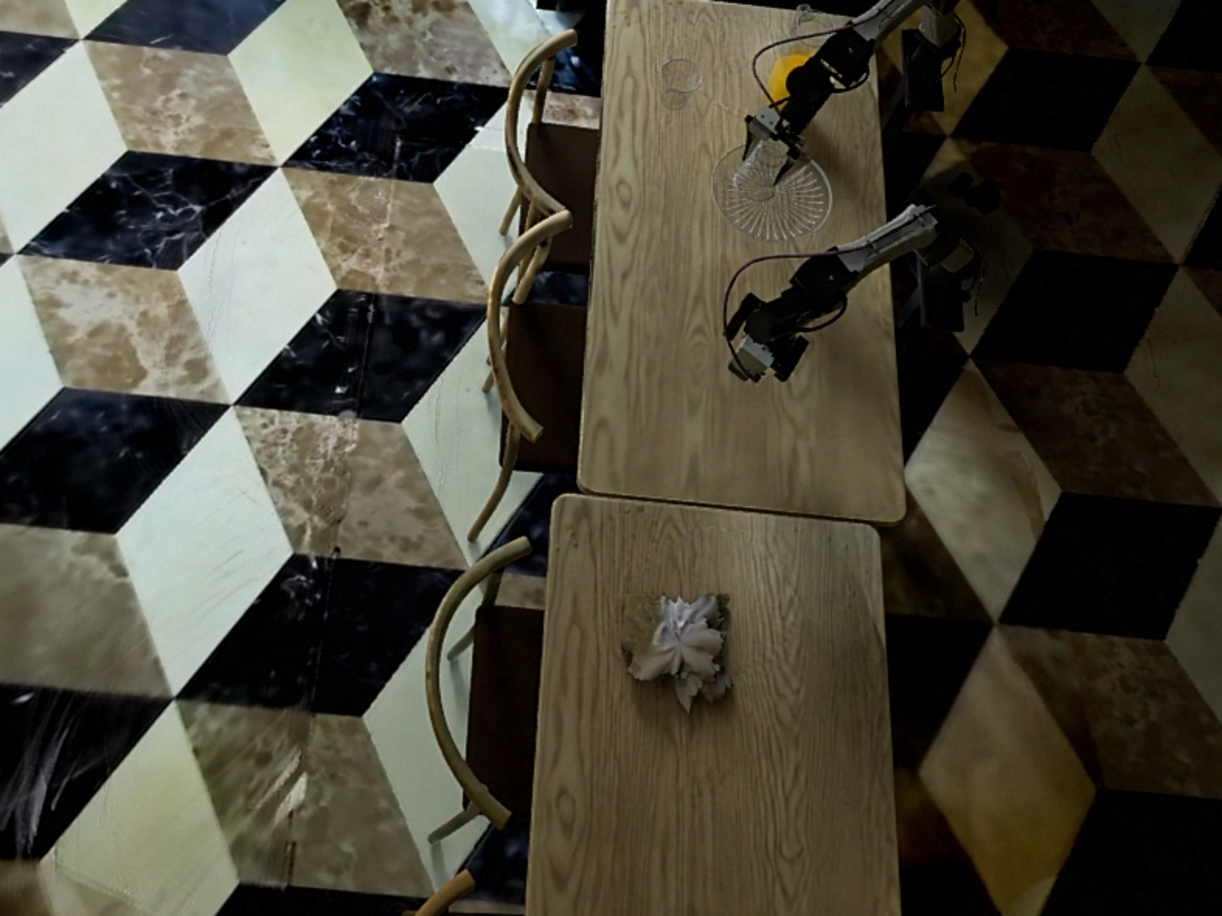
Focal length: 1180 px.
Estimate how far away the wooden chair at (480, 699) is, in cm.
206.9
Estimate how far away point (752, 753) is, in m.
1.95
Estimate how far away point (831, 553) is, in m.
2.10
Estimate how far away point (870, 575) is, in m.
2.09
